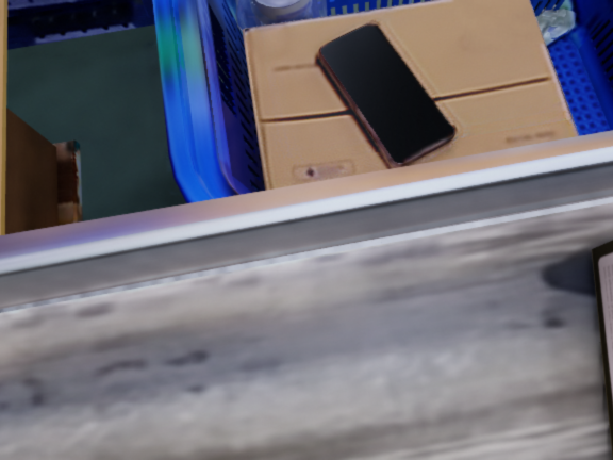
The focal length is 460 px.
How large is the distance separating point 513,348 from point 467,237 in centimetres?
5.4

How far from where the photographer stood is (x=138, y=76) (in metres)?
1.264

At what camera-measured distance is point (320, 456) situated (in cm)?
20.0

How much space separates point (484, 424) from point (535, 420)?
0.073 ft

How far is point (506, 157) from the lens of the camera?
0.775 feet

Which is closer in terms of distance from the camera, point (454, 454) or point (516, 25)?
point (454, 454)

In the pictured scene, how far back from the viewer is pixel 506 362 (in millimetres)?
206

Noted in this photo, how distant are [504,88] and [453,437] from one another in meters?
0.412

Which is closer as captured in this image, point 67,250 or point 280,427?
point 67,250

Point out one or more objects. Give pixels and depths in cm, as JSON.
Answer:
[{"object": "black phone", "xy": [413, 119], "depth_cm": 47.9}]

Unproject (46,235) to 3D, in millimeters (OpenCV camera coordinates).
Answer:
(-131, 3, 236)

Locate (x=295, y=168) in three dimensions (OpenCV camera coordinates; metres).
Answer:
(-0.011, -0.063, 0.478)

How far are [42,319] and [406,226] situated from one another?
0.177 metres

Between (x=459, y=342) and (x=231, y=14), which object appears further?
(x=231, y=14)

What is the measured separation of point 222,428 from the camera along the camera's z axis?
0.205 m

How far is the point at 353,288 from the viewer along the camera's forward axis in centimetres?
21.9

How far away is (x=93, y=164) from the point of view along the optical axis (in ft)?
3.926

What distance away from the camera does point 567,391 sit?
20.2cm
